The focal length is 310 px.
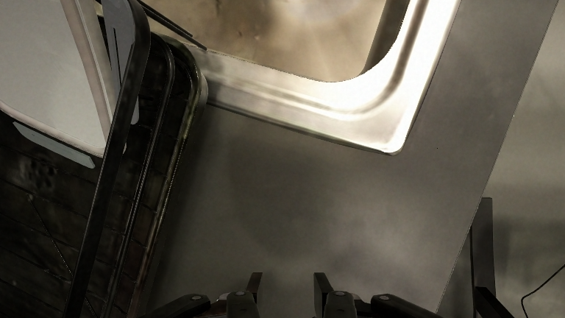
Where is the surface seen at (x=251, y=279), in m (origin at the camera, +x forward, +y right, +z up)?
(0.172, -0.017, -0.066)

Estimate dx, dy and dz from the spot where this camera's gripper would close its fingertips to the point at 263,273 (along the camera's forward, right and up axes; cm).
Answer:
(7.1, -1.9, -1.6)

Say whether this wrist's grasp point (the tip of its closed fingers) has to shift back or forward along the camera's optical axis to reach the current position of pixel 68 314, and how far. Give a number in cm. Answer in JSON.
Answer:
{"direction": "back", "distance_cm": 4.1}

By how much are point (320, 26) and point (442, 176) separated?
0.226 meters

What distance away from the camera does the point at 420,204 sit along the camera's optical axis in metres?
0.229

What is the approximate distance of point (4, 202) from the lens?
297 mm

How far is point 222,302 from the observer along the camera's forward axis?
0.146 metres

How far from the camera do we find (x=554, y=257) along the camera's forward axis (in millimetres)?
961

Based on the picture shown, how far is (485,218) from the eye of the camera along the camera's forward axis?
3.049 feet

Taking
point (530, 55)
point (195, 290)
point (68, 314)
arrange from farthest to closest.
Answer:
1. point (195, 290)
2. point (530, 55)
3. point (68, 314)

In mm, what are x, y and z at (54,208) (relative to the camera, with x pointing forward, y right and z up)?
(284, -206, -45)

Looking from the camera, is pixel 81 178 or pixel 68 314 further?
pixel 81 178

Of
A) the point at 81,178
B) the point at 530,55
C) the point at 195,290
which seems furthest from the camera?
the point at 195,290

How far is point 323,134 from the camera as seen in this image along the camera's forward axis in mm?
239

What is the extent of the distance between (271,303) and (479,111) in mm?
214

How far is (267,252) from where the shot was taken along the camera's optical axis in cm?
25.7

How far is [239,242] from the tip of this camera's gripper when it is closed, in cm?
8.5

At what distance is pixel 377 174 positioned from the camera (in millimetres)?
235

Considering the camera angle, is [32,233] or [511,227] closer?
[32,233]

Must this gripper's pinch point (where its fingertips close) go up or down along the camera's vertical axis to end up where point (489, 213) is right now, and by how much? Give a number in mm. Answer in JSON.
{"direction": "down", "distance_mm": 81}

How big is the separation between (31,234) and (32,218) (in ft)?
0.048

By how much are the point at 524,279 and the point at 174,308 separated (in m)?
1.213

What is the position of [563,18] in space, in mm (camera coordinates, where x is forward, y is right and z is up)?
(931, 831, 415)

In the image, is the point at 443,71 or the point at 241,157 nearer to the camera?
the point at 443,71

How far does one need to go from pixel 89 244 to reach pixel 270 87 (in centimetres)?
16.2

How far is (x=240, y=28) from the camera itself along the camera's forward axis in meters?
0.382

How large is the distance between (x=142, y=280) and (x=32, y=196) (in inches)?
6.16
